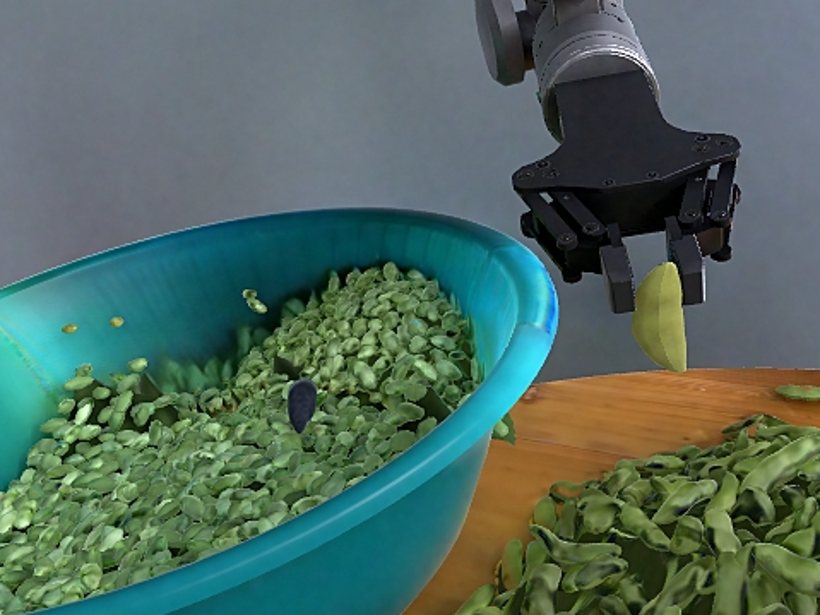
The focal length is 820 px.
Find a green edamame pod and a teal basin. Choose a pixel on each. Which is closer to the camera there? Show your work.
Green edamame pod: pixel (656, 328), depth ≈ 28.5 cm
Teal basin: pixel (106, 367), depth ≈ 59.5 cm
Compare the depths: 28.5 < 59.5
Closer: green edamame pod
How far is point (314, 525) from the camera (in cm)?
29.9
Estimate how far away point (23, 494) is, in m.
0.506
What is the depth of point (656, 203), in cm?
31.7
